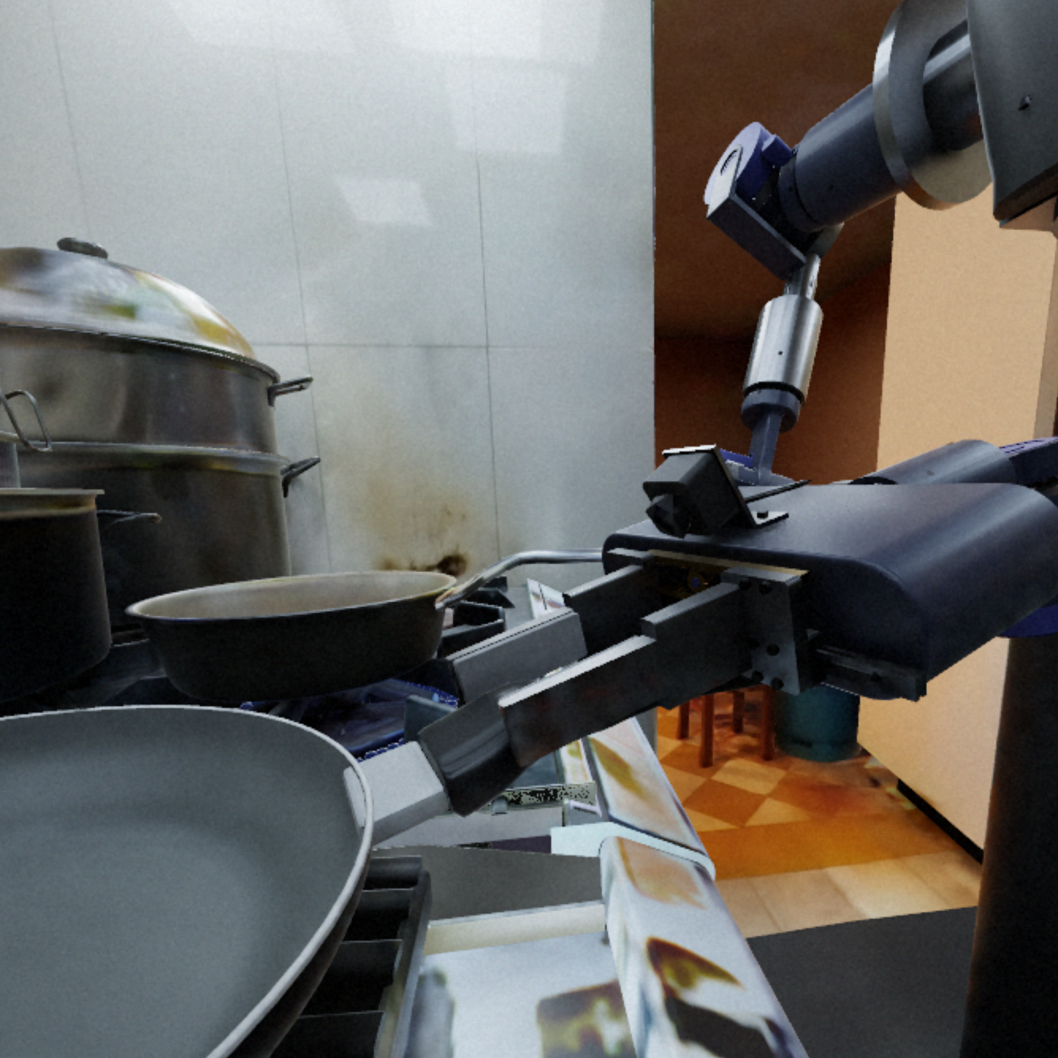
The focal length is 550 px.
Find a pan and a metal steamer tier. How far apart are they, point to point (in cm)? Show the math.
Pan: pixel (350, 634), depth ≈ 31.2 cm
Metal steamer tier: pixel (144, 382), depth ≈ 50.2 cm
Difference in the image plane ≈ 34.9 cm
Depth difference = 50.2 − 31.2 = 19.0 cm
Distance = √(difference in the image plane² + depth difference²) = √(34.9² + 19.0²) = 39.7 cm
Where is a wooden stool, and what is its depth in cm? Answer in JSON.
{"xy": [707, 761], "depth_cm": 196.7}
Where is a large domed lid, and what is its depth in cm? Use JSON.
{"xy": [24, 273], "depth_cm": 46.3}
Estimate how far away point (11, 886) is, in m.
0.154
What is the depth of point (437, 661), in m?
0.390
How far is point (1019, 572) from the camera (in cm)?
16.3
